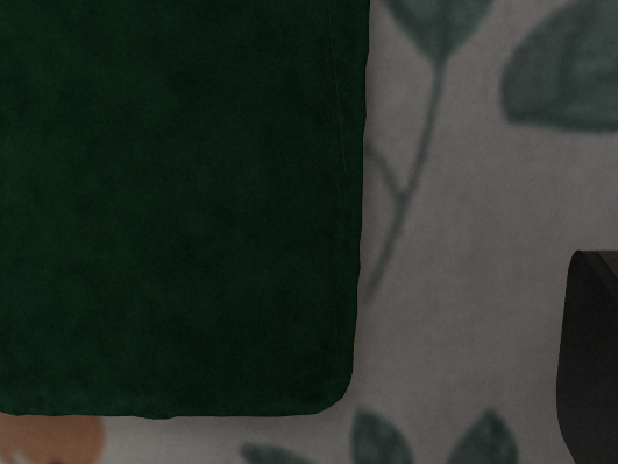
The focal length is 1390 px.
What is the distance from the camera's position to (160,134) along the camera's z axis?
227 mm

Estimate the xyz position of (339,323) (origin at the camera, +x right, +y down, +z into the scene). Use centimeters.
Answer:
(0.5, 1.6, 23.9)

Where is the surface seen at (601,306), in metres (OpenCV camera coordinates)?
(0.029, 0.007, 0.140)

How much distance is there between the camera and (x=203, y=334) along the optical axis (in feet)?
0.780

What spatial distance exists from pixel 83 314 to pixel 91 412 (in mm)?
18

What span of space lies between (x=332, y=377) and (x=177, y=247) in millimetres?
36

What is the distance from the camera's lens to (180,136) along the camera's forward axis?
0.745 feet

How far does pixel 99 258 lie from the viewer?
232 millimetres

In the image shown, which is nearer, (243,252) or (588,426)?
(588,426)

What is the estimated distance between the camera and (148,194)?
23.0cm

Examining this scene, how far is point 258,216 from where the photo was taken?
0.762 ft

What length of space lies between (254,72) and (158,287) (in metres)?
0.040

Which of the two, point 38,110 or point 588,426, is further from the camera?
point 38,110

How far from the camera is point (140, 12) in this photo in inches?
8.68

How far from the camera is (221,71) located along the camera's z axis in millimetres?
224

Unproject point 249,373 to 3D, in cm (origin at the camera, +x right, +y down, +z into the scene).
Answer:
(-1.0, 2.5, 24.1)

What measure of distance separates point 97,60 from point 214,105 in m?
0.020

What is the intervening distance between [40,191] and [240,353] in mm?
44

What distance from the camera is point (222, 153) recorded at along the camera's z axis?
22.9 cm

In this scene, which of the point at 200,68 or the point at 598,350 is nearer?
the point at 598,350

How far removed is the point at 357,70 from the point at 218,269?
4.1cm
